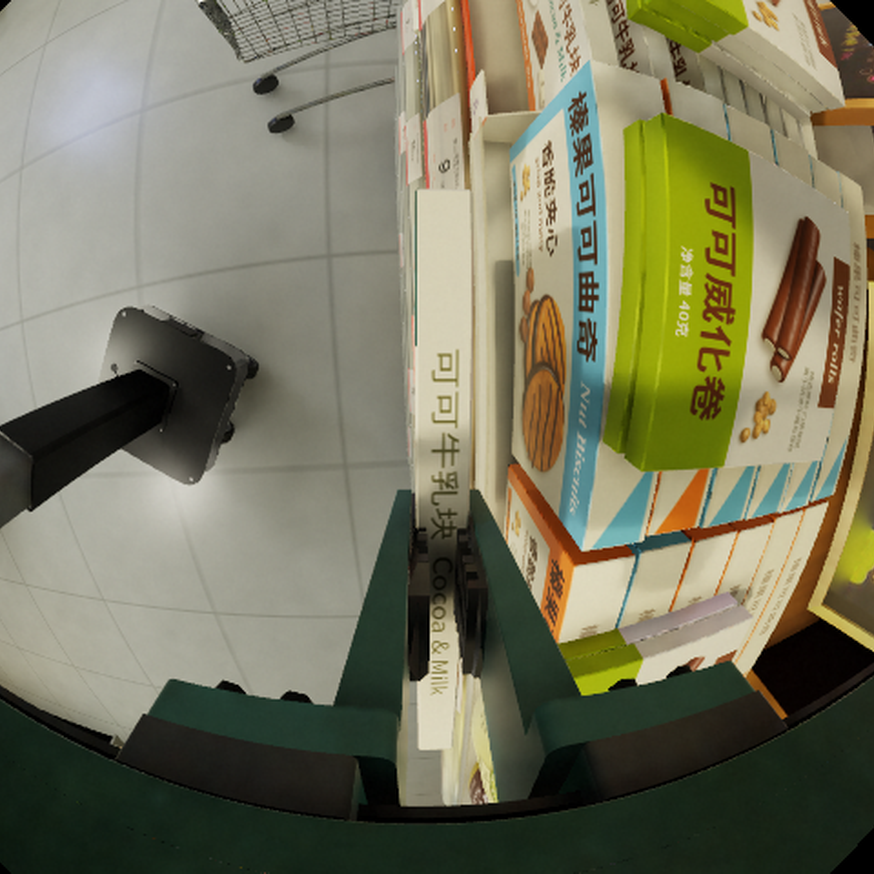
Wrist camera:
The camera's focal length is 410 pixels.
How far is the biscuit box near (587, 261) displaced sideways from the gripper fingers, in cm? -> 4.8 centimeters right or so.
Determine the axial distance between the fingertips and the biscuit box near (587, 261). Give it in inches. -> 0.9 inches.
